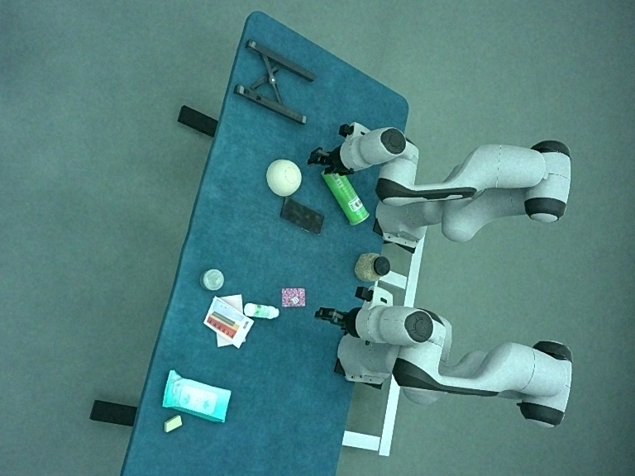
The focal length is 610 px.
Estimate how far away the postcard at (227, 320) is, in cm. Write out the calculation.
Physical size ≈ 8.6 cm
Opposite edges: (219, 334), (235, 309)
Size in pixels = √((235 − 219)² + (334 − 309)²) = 30 px
Depth = focal length × physical size / size in pixels = 610 × 8.6 / 30 = 174.9 cm
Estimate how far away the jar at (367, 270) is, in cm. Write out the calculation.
Physical size ≈ 9.3 cm
Opposite edges: (366, 253), (369, 281)
Size in pixels = √((369 − 366)² + (281 − 253)²) = 28 px
Depth = focal length × physical size / size in pixels = 610 × 9.3 / 28 = 202.6 cm
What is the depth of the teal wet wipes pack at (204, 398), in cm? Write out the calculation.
Physical size ≈ 18.4 cm
Opposite edges: (165, 387), (227, 405)
Size in pixels = √((227 − 165)² + (405 − 387)²) = 65 px
Depth = focal length × physical size / size in pixels = 610 × 18.4 / 65 = 172.7 cm
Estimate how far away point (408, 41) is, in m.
3.34
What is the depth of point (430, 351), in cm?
137.9
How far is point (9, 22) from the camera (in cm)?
217.9
